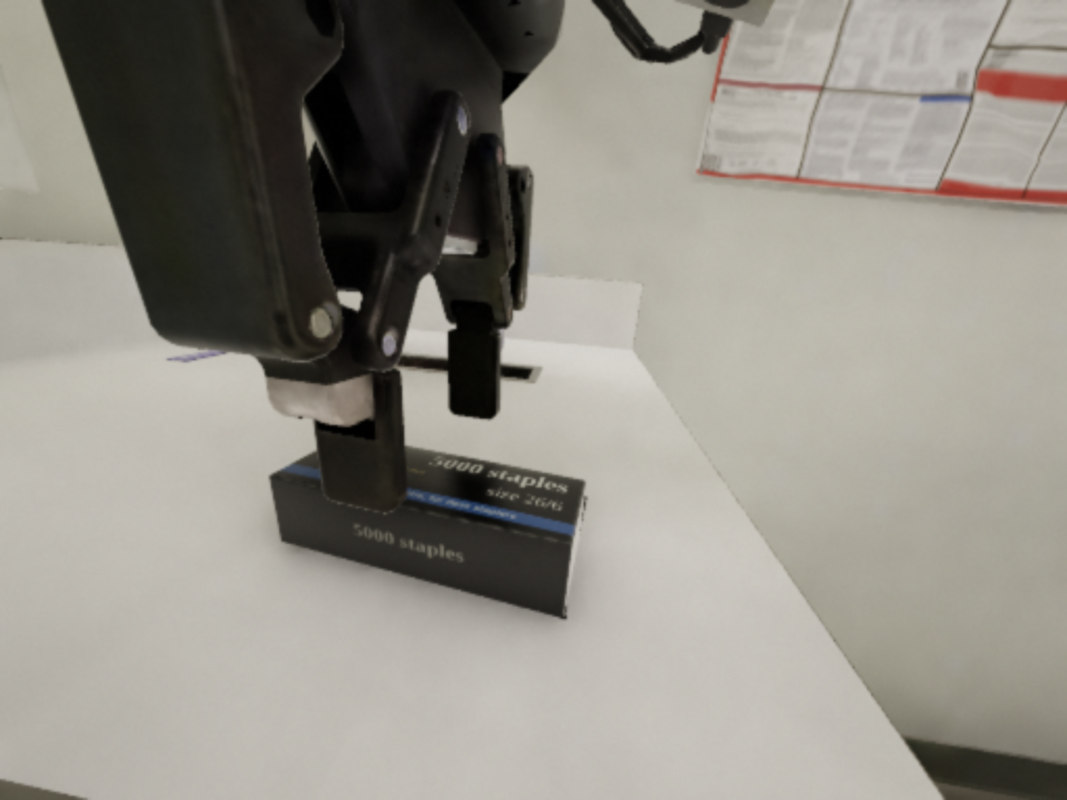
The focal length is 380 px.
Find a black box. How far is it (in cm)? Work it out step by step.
Pixel: (457, 503)
Edges: (411, 577), (436, 452)
Span in the image = √((436 - 411)² + (577 - 452)²) = 127 px
Real span ≈ 4.6 cm
Distance = focal length · real span / span in the image = 380 · 4.6 / 127 = 13.8 cm
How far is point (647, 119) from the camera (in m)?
0.530
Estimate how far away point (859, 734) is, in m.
0.096
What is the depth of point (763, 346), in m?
0.603
